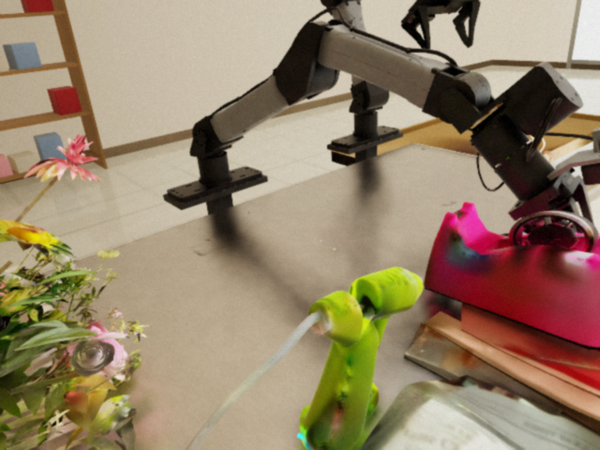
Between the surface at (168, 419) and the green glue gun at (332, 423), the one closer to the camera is the green glue gun at (332, 423).
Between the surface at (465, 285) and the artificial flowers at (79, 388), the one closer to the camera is the artificial flowers at (79, 388).
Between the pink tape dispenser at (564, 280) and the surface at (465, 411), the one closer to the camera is the surface at (465, 411).
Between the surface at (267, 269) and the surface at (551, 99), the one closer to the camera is the surface at (551, 99).
